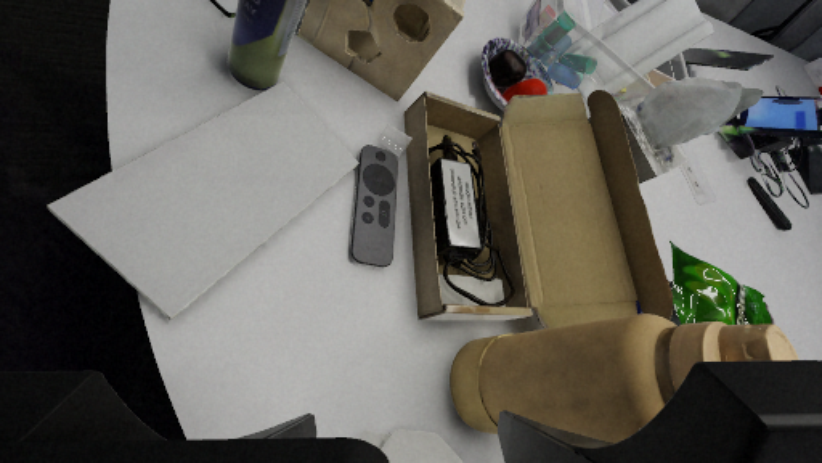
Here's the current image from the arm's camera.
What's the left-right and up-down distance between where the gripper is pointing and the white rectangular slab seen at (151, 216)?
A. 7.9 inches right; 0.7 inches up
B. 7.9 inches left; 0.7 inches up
B.
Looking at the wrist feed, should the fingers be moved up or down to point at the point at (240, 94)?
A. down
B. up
B.
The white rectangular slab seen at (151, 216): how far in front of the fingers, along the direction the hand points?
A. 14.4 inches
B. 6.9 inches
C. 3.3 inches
B.
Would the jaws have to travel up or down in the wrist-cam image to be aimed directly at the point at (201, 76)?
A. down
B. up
B.
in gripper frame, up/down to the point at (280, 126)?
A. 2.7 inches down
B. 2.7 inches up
B.
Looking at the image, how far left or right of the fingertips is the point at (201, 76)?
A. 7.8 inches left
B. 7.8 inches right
A.
